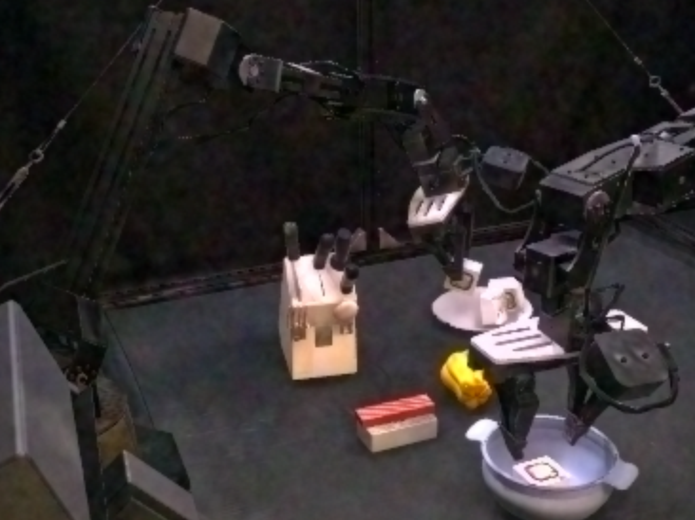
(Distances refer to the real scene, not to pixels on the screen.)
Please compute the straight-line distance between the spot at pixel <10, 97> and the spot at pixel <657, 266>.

I get 0.864 metres.

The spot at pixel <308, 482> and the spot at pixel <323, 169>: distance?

I get 0.541 metres.

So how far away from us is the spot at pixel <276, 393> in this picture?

1.077 metres or so.

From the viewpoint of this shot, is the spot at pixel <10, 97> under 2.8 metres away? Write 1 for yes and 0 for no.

1

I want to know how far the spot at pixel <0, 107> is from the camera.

The camera is 1.173 metres from the spot at pixel <0, 107>.

